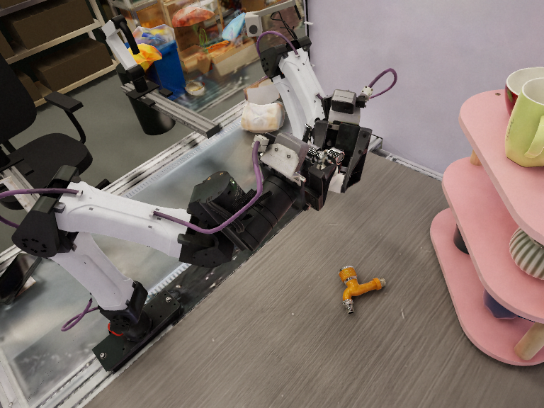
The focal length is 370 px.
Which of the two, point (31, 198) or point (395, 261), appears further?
point (31, 198)

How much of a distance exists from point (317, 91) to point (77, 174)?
540 mm

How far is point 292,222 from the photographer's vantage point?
40.92 inches

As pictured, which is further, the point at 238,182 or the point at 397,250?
the point at 238,182

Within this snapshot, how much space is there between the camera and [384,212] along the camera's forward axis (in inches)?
40.19

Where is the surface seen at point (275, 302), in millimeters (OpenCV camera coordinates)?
(9, 232, 874)

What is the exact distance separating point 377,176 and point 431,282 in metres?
0.379

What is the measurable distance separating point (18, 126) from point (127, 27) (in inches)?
40.51

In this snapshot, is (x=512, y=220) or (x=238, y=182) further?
(x=238, y=182)

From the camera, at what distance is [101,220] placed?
52.5 cm

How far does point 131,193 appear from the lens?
3.984ft

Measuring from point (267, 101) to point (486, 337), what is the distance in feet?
3.563

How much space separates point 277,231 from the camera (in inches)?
40.05

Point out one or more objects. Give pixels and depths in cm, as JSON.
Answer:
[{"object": "orange water faucet", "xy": [348, 275], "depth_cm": 85.6}]

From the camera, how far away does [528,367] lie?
0.709 meters

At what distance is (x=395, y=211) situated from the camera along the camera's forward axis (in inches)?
40.07

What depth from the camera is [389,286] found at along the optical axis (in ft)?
2.834

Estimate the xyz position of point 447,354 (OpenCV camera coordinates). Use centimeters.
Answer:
(35.2, 30.3, 74.4)
